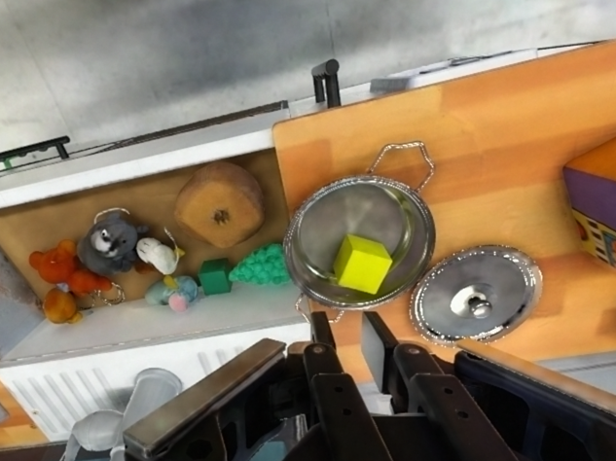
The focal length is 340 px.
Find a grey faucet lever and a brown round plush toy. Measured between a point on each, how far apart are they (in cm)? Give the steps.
Grey faucet lever: at (102, 437), depth ≈ 28.5 cm
Brown round plush toy: at (226, 197), depth ≈ 27.7 cm
Offset across the image ≈ 22.7 cm
Depth offset = 28.5 - 27.7 = 0.8 cm
Total distance = sqrt(offset across the image^2 + depth offset^2) = sqrt(22.7^2 + 0.8^2) = 22.7 cm
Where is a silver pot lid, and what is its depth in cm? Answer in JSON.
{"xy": [448, 298], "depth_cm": 27.1}
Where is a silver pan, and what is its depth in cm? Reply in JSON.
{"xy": [390, 203], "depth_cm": 23.9}
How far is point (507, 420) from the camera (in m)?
0.107
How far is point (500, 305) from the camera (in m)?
0.273
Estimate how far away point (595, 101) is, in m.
0.206
